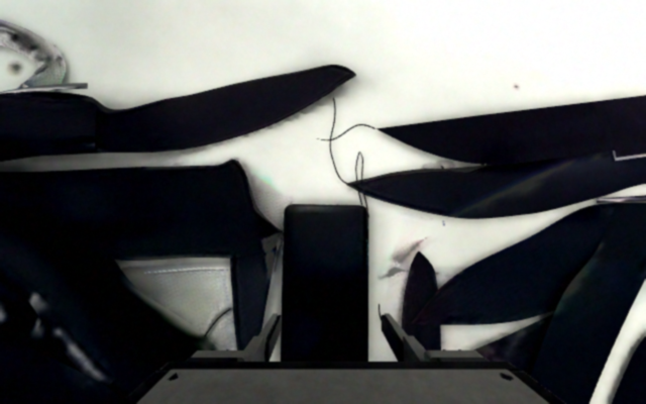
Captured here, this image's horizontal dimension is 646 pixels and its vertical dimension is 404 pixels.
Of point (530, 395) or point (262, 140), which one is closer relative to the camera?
point (530, 395)

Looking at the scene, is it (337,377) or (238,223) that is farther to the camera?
(238,223)

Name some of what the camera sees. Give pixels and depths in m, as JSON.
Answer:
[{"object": "black phone", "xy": [310, 298], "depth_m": 0.217}, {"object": "black pointed strap", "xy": [55, 117], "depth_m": 0.196}]

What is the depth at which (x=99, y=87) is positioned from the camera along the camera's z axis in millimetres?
231

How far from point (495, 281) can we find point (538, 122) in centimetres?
17.1

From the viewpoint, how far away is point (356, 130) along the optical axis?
0.242 metres

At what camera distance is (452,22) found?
25.6 centimetres

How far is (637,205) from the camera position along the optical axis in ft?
0.813

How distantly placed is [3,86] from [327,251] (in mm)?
351

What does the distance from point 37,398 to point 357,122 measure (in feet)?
1.061

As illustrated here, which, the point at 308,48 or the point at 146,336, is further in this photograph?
the point at 308,48

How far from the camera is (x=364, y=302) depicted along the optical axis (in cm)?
22.0

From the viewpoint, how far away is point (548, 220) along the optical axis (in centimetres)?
24.6

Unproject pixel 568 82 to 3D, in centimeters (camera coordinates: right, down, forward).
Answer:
(27.1, -13.2, 25.8)

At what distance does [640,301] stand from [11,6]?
0.707m

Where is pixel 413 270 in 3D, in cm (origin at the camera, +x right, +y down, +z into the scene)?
(9.0, 6.8, 23.3)

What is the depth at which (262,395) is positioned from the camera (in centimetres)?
8.4

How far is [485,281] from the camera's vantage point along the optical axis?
0.235m
